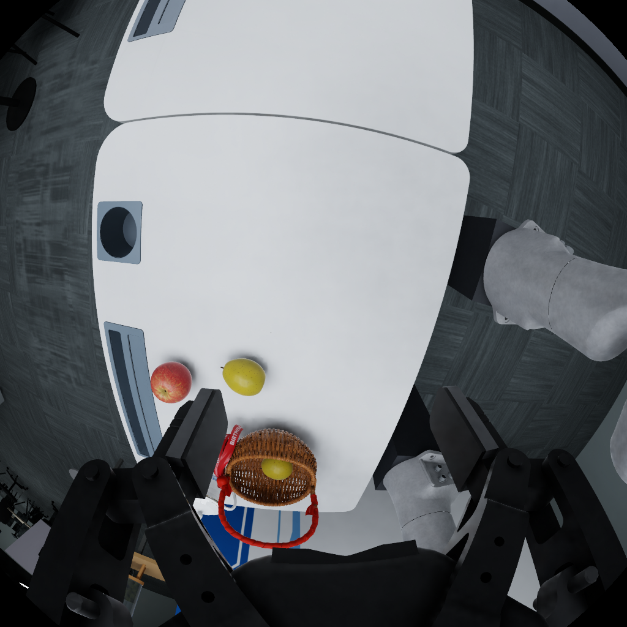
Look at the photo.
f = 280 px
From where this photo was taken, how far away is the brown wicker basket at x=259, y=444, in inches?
16 in
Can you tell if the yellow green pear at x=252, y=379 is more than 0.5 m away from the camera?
no
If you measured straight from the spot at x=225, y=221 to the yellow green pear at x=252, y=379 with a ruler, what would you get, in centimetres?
23 cm
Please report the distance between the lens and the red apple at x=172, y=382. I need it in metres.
0.39 m
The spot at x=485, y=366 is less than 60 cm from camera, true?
no
